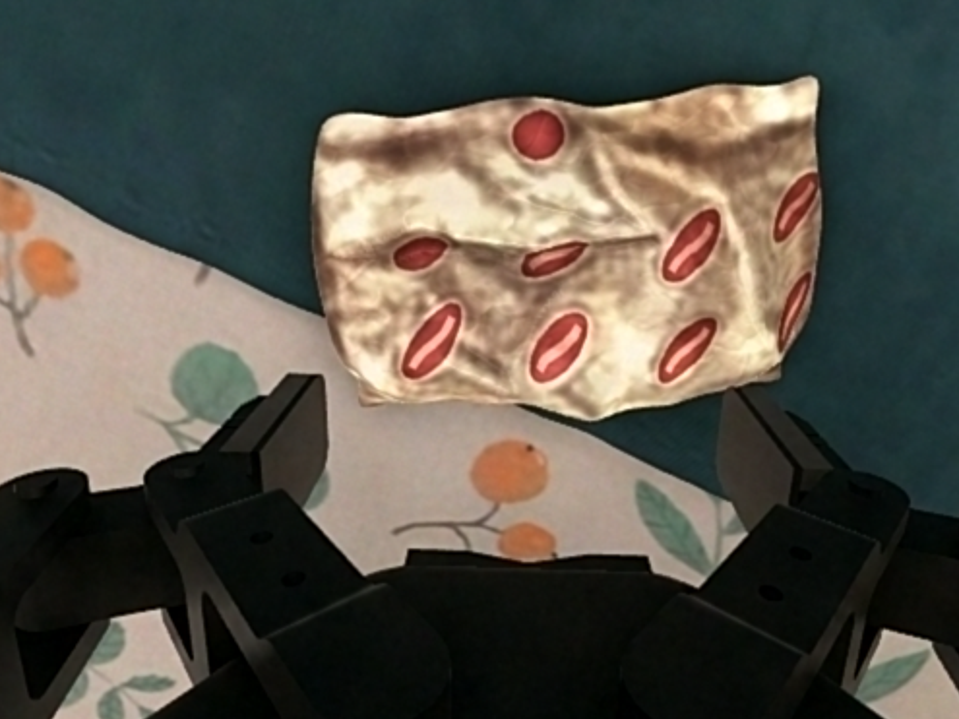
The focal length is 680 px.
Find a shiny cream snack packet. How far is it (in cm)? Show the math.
Pixel: (636, 309)
Endpoints: (316, 276), (819, 239)
Apparent size = √((819 - 316)² + (276 - 239)²) = 504 px
Physical size ≈ 15.4 cm
Depth = focal length × physical size / apparent size = 680 × 15.4 / 504 = 20.8 cm
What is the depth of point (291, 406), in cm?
12.5
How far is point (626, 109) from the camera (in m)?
0.20
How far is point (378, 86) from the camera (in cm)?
21.1
